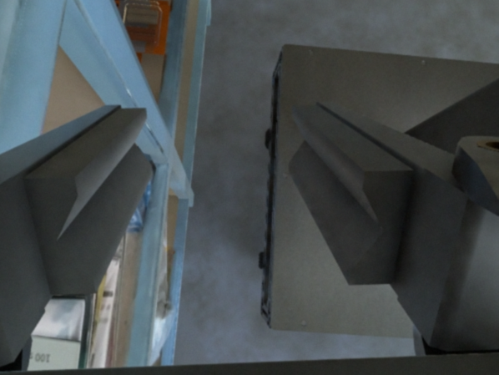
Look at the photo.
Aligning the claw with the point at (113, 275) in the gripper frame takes 0.137 m left and 0.253 m down.
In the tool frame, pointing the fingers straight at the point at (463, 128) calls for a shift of 0.305 m right and 0.075 m down.
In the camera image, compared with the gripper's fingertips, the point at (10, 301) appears lower.
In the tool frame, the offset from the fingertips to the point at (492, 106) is 0.307 m right, 0.042 m down and 0.276 m forward.
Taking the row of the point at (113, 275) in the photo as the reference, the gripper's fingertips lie above it.
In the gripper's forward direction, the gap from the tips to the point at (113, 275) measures 0.270 m.
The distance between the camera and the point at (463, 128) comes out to 0.437 m.
